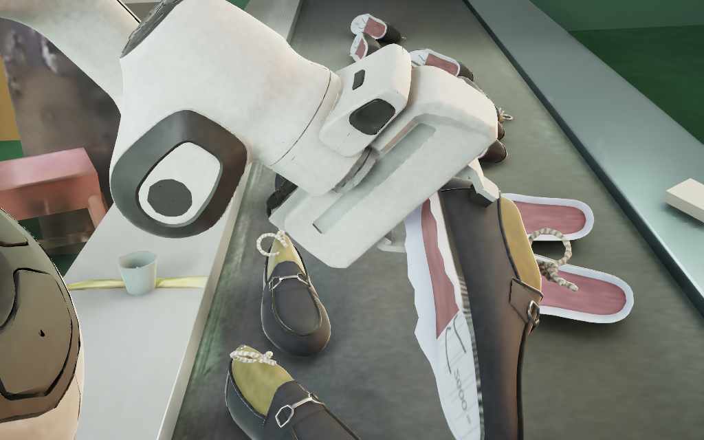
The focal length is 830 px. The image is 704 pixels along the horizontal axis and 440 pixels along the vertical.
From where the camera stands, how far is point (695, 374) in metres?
0.980

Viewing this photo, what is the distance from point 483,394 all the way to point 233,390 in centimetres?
40.7

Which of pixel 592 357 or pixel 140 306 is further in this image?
pixel 140 306

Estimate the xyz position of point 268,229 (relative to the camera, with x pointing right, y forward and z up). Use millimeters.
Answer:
(-142, 1417, -16)

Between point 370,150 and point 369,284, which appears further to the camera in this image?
point 369,284

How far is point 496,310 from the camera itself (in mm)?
600

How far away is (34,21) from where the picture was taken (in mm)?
639

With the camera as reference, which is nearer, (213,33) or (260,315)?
(213,33)

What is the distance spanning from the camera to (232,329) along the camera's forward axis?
112.1 centimetres

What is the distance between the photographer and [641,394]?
948 mm

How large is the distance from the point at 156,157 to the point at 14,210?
1.756m

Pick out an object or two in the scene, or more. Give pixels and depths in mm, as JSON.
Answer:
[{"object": "dark shoe", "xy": [300, 331], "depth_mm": 1027}]

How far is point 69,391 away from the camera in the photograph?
0.180 m

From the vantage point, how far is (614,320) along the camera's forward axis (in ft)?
3.421

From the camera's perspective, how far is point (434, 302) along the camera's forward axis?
0.670m

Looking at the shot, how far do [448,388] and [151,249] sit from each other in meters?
0.757

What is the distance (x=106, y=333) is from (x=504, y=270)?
0.608 m

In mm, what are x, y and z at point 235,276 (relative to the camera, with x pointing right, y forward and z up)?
(-177, 1264, -85)
